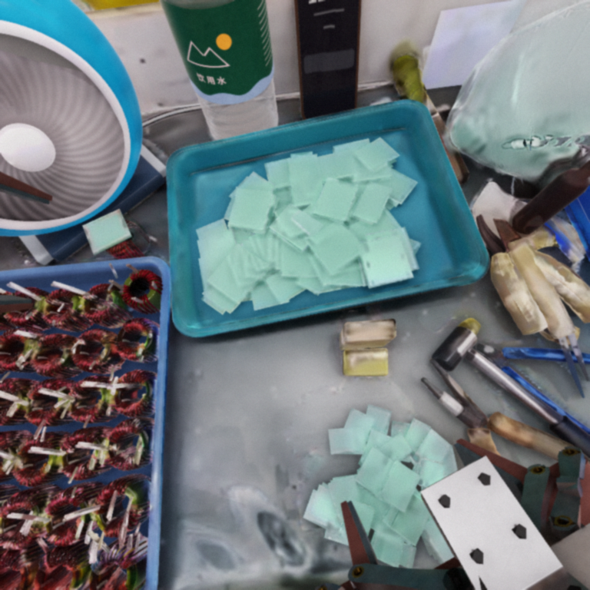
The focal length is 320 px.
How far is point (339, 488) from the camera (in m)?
0.302
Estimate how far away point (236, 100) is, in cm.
36.4
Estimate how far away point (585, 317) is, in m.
0.310
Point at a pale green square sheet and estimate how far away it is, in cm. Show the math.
Position in the image: (377, 262)
Edges: (362, 266), (406, 255)
Apparent size = sqrt((406 - 362)^2 + (266 - 255)^2) = 45 px
Real size ≈ 4.9 cm
Distance from the camera = focal length * real size / apparent size = 320 * 4.9 / 45 = 34.8 cm
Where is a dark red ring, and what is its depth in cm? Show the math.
Position in the image: (86, 353)
Edges: (76, 343), (124, 361)
Apparent size = sqrt((124 - 76)^2 + (361 - 343)^2) = 51 px
Real size ≈ 5.4 cm
Distance from the camera = focal length * real size / apparent size = 320 * 5.4 / 51 = 33.9 cm
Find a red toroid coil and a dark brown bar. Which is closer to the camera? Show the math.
Red toroid coil: pixel (150, 282), depth ≈ 34.8 cm
Dark brown bar: pixel (555, 191), depth ≈ 30.9 cm
Comparison: 30.9 < 34.8
Answer: dark brown bar
